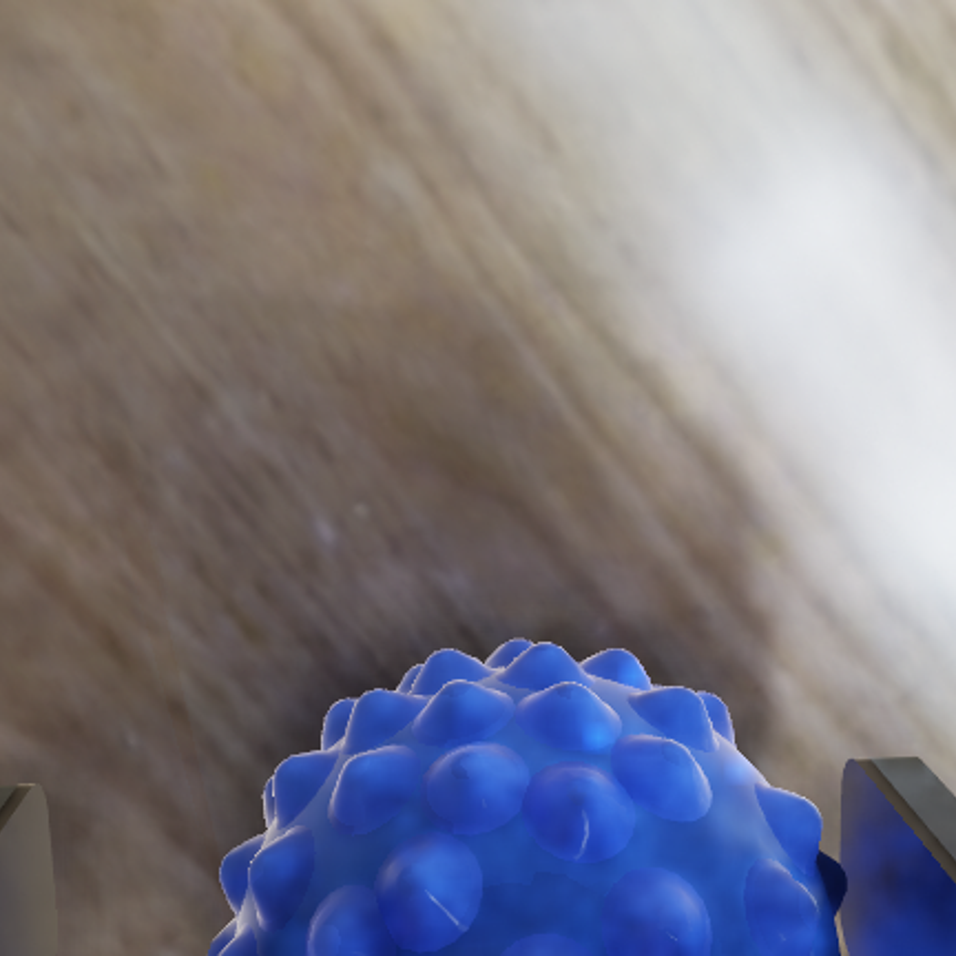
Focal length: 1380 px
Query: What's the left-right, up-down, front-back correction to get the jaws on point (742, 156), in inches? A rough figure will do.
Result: right by 1, then up by 3, then forward by 1
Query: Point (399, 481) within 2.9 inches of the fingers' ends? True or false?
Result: True
